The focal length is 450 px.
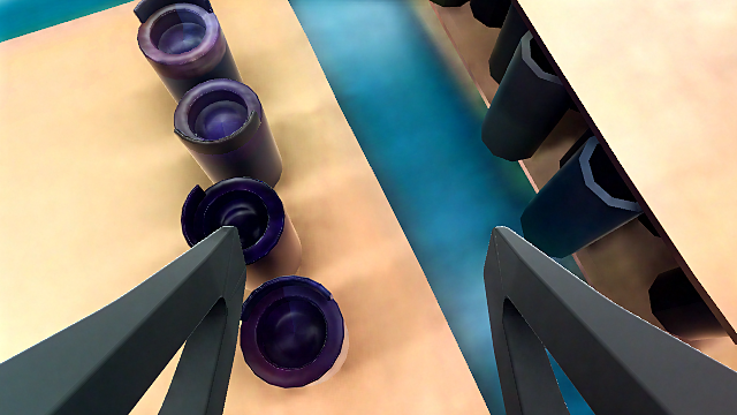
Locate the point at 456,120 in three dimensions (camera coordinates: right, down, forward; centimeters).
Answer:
(4.1, -4.0, 21.0)

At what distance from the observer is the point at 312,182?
19.5 cm

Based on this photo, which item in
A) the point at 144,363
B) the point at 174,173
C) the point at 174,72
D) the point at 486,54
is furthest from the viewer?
the point at 486,54

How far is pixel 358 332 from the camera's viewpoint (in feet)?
0.568

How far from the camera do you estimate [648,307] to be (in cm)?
17.7

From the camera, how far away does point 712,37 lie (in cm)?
15.1

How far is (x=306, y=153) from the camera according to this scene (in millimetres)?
200

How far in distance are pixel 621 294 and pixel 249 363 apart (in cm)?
14.4

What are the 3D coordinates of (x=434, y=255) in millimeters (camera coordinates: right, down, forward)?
(27, 20, 187)

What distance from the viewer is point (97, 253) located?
183mm

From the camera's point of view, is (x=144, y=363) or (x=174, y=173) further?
(x=174, y=173)

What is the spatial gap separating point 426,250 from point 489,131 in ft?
0.189

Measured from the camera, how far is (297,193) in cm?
19.3

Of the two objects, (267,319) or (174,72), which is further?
(174,72)

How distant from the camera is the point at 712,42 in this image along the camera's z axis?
0.150 metres

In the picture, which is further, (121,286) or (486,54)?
(486,54)

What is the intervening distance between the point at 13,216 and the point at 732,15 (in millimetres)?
283

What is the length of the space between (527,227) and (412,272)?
0.164 feet

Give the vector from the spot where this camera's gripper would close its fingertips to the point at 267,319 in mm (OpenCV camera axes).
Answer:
(-30, 25, 39)

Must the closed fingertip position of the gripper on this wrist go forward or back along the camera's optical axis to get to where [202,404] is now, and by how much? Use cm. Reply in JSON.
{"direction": "back", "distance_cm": 1.9}

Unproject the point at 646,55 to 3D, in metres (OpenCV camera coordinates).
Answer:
(0.091, -0.050, 0.148)

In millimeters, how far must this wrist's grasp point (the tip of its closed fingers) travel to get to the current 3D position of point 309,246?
90

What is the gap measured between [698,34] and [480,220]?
9.8cm

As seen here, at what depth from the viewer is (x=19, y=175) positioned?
0.195 metres

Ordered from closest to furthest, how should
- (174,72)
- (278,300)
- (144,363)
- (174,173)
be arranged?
(144,363)
(278,300)
(174,72)
(174,173)

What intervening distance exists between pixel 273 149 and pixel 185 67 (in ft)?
0.139

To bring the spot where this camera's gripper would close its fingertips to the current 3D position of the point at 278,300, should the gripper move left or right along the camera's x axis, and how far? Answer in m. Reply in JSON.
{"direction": "left", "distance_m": 0.026}
